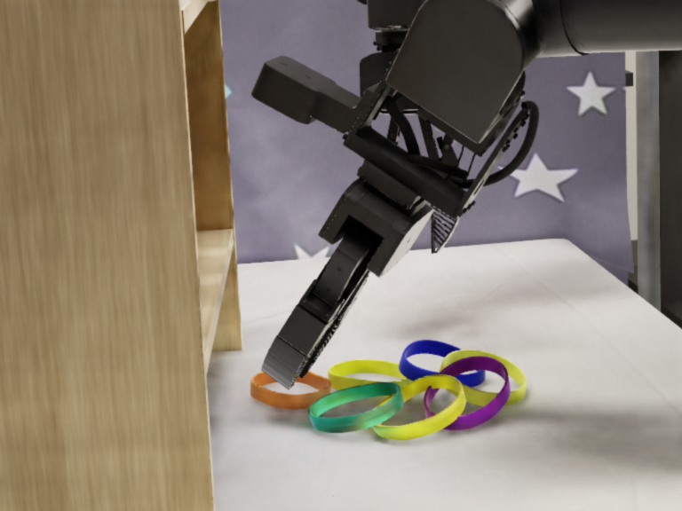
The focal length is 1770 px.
Input: how far away is the purple wristband located at 460,365 from the camera in this shot
Output: Estimated at 4.3ft.
Input: how far away is the yellow wristband located at 394,432 from the camera in this shot
Output: Estimated at 4.1ft.
Input: how far away is the blue wristband located at 408,367 from the camera in this shot
Output: Estimated at 4.4ft.
Input: how far away is point 179,343 from the camera in this shot
Output: Estimated at 3.6ft.
Input: how far away is point 140,112 from the camera in this shot
Output: Estimated at 3.5ft.
